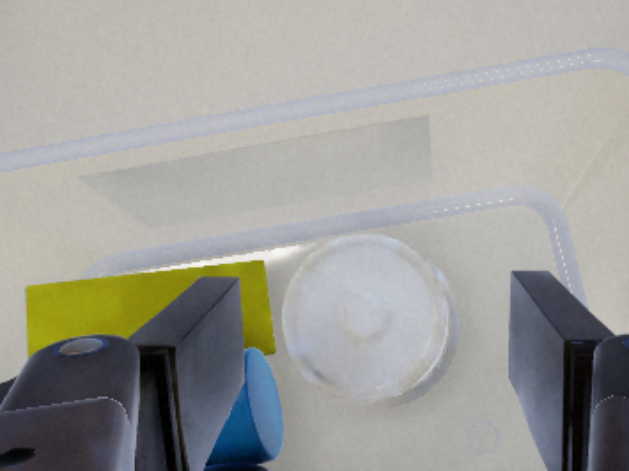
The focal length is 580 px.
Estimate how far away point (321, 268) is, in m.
0.134
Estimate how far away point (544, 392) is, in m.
0.086
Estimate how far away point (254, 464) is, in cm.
14.7
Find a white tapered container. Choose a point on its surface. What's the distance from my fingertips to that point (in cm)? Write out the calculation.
Where the fingertips would meet: at (377, 326), depth ≈ 11.6 cm
White tapered container: at (390, 344), depth ≈ 12.9 cm
Ahead = object depth - fingertip depth = 12.9 - 11.6 = 1.3 cm
Right of the fingertips ≈ 0.3 cm
Down from the fingertips ≈ 0.7 cm
Distance = √(ahead² + right² + down²) = √(1.3² + 0.3² + 0.7²) = 1.5 cm
